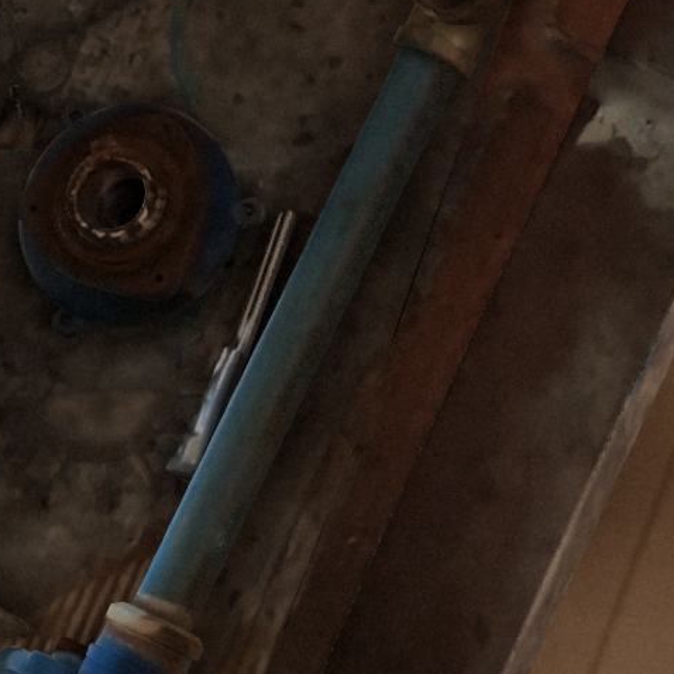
range to the rusty blue housing at (121,260):
1.88 m
the rusty blue housing at (121,260) measured width:
0.10 m
